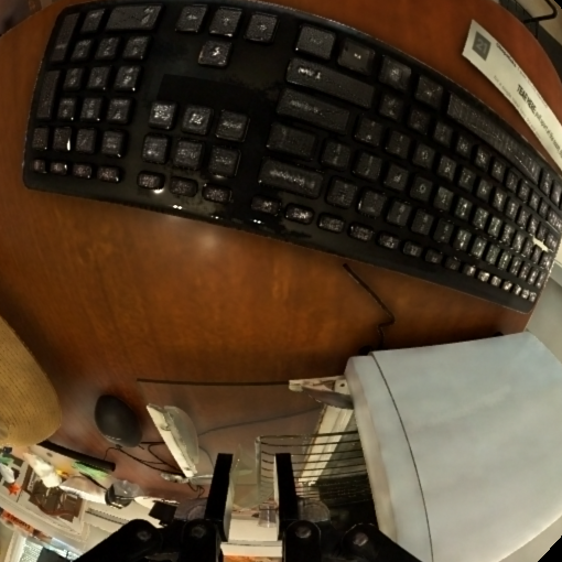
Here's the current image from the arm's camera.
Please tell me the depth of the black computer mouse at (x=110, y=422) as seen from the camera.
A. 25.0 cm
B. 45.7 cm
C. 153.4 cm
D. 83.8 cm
A.
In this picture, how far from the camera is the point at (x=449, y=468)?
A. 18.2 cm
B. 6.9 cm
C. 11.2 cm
C.
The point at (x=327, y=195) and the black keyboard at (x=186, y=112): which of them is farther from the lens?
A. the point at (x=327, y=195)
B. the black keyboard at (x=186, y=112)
A.
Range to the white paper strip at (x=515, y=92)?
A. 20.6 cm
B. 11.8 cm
B.
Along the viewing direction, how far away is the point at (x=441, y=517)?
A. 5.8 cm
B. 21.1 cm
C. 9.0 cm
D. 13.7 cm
C.
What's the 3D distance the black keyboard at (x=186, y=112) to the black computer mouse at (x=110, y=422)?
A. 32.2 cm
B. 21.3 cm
A.
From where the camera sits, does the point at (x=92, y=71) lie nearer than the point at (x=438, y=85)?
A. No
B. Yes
B.
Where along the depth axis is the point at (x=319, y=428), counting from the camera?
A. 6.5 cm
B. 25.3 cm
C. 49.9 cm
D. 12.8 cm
B.
